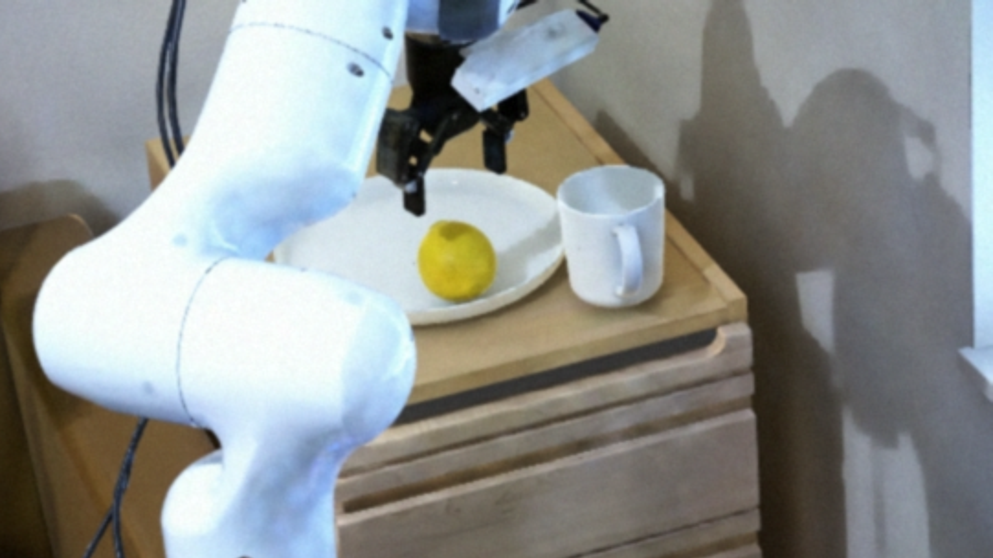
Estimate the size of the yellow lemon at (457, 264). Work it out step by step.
True span ≈ 7.1 cm
Opposite edges: (457, 220), (457, 302)
Span in pixels = 302 - 220 = 82 px
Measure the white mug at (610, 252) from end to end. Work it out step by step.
True span ≈ 12.5 cm
Opposite edges: (610, 165), (610, 306)
Span in pixels = 306 - 165 = 141 px
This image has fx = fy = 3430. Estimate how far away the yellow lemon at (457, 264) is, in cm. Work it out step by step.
Distance from the camera = focal length * true span / span in pixels = 3430 * 7.1 / 82 = 297.0 cm
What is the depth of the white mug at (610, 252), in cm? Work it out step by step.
Distance from the camera = focal length * true span / span in pixels = 3430 * 12.5 / 141 = 304.1 cm
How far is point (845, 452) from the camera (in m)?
3.095
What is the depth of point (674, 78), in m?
3.304
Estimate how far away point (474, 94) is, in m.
2.750
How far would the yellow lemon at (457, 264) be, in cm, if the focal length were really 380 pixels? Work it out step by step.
Distance from the camera = focal length * true span / span in pixels = 380 * 7.1 / 82 = 32.9 cm
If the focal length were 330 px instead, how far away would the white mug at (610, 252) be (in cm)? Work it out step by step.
Distance from the camera = focal length * true span / span in pixels = 330 * 12.5 / 141 = 29.3 cm
